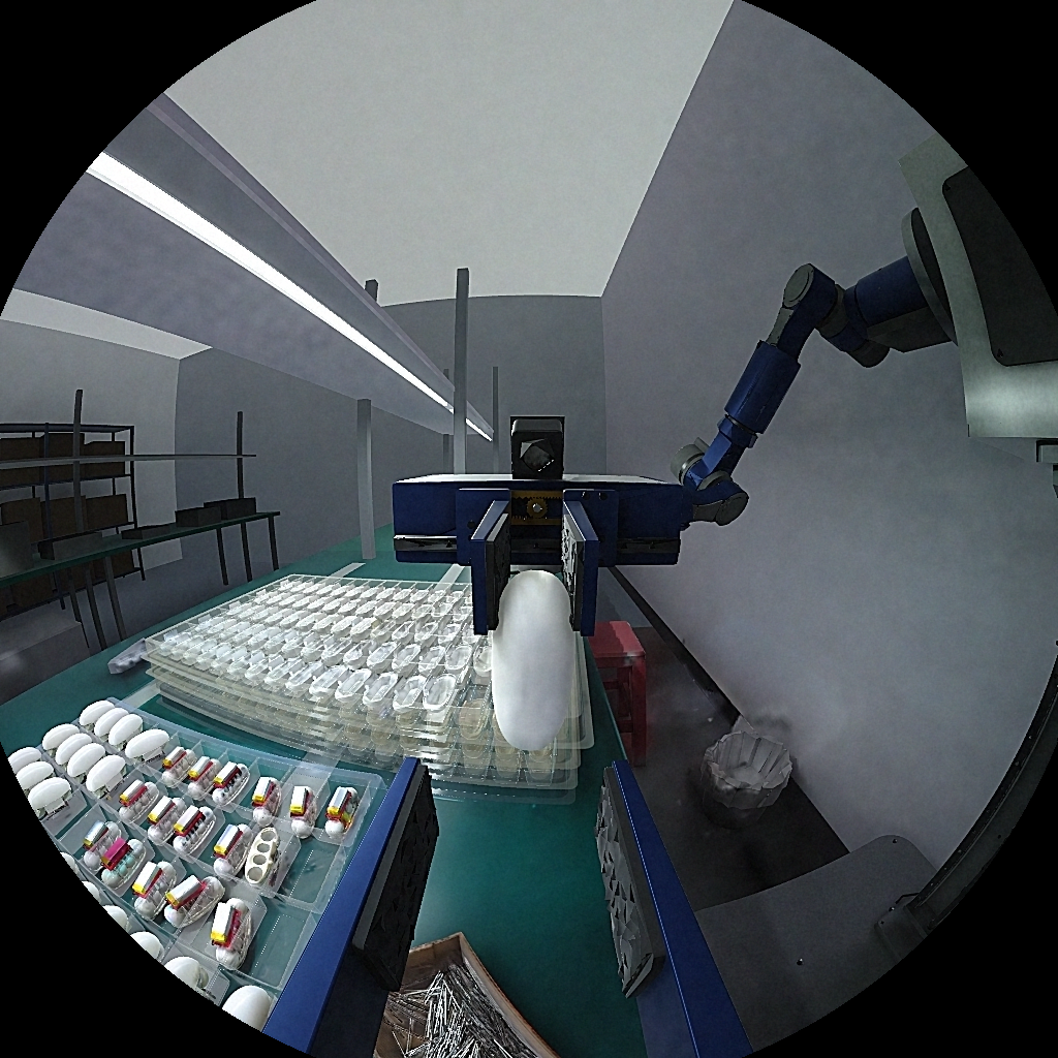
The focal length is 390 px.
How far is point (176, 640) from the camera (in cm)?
35.7
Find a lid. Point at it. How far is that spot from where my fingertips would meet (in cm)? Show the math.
Where the fingertips would meet: at (516, 803), depth ≈ 8.1 cm
Lid: at (525, 714), depth ≈ 10.1 cm
Ahead = object depth − fingertip depth = 10.1 − 8.1 = 2.0 cm
Right of the fingertips ≈ 0.2 cm
Down from the fingertips ≈ -1.6 cm
Total distance = √(ahead² + right² + down²) = √(2.0² + 0.2² + (-1.6)²) = 2.6 cm
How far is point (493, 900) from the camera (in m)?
0.19
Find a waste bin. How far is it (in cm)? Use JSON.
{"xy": [732, 804], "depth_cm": 80.1}
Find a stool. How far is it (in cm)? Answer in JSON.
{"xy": [627, 657], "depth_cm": 117.4}
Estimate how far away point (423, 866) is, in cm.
6.3
